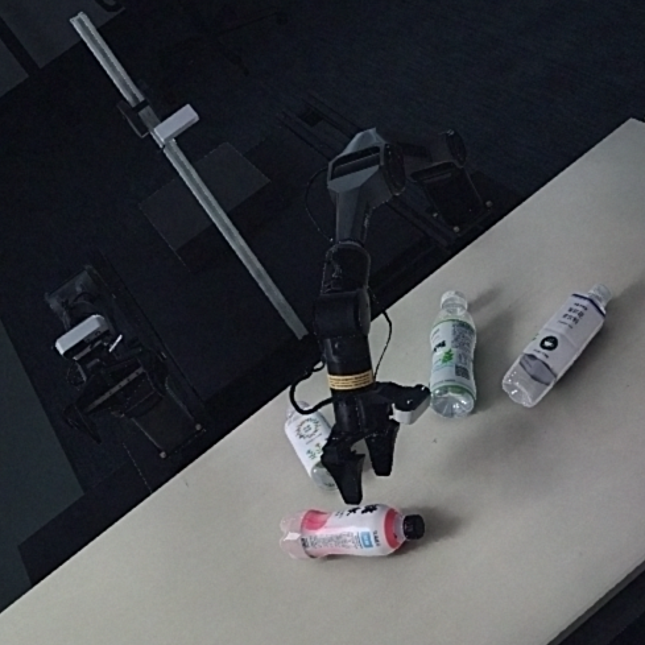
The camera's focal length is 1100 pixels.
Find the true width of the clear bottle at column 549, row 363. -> ~6 cm.
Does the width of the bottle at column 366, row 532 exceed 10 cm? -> No.
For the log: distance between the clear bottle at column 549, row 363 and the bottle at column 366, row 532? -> ~34 cm.
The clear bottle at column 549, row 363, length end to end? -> ~20 cm.
